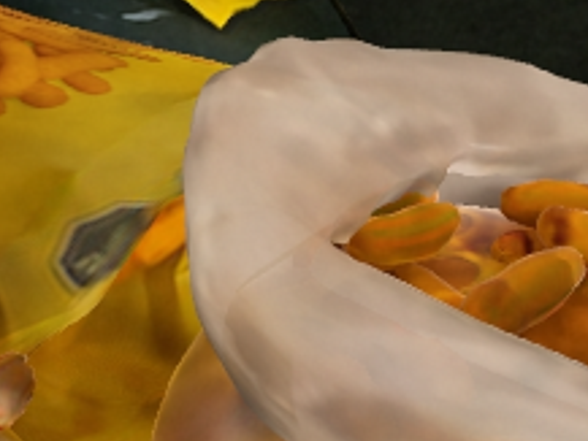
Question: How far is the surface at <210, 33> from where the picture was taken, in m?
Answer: 0.826 m

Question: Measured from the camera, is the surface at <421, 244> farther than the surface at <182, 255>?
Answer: no

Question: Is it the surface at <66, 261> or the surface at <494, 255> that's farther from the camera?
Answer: the surface at <66, 261>

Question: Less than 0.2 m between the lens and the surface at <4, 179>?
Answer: no

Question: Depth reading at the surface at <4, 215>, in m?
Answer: 0.452 m

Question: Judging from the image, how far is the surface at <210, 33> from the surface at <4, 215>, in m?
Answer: 0.388 m

